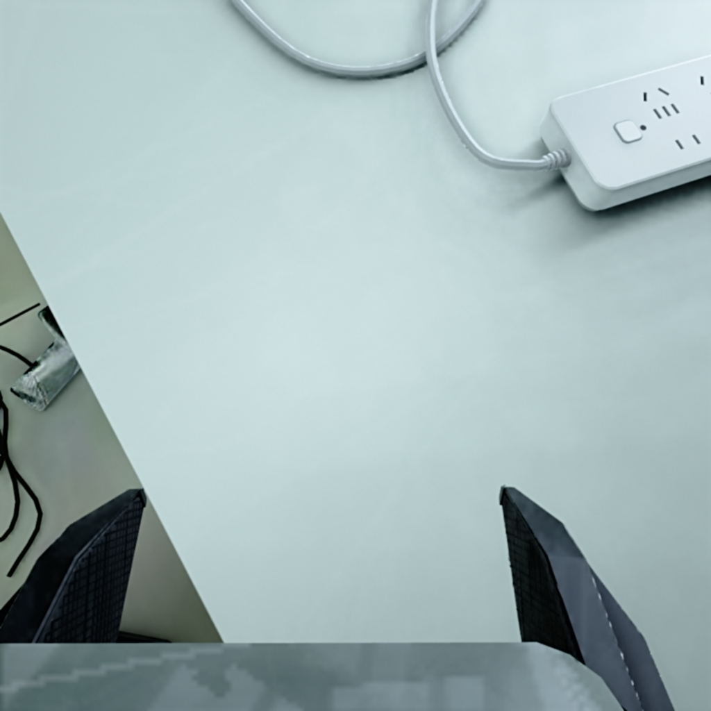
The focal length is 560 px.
Counting only the direction the gripper points, the white power strip seen at (632, 115) is ahead of the jaw tips by 9.8 inches.
The horizontal offset in the image from the tool tip to the spot at pixel (586, 196) is 5.3 inches to the right.
The spot at pixel (465, 16) sits 14.1 inches from the gripper's fingertips.
